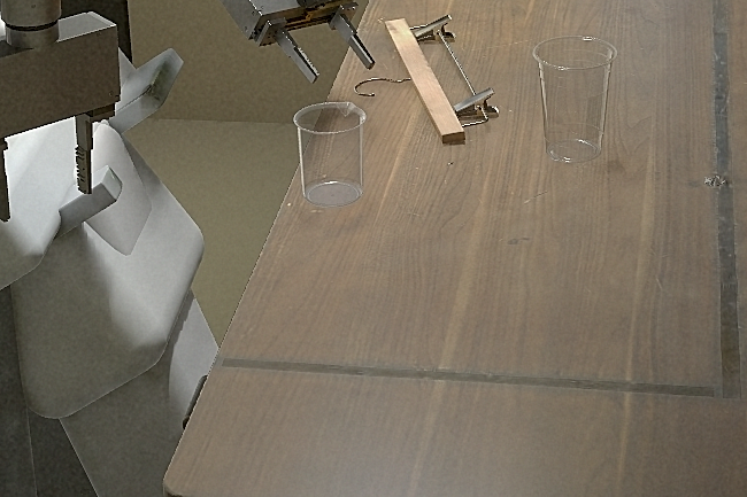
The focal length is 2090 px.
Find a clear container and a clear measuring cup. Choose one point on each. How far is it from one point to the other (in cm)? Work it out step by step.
Clear container: pixel (585, 61), depth ≈ 236.8 cm
Clear measuring cup: pixel (328, 137), depth ≈ 223.9 cm
Gap across the image ≈ 30.8 cm
Depth gap = 236.8 − 223.9 = 12.9 cm
Straight-line distance = √(gap across the image² + depth gap²) = √(30.8² + 12.9²) = 33.4 cm
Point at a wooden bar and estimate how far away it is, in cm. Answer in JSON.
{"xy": [425, 88], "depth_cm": 252.6}
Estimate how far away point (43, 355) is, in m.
2.493
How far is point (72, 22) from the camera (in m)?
1.838
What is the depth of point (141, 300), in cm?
249.0
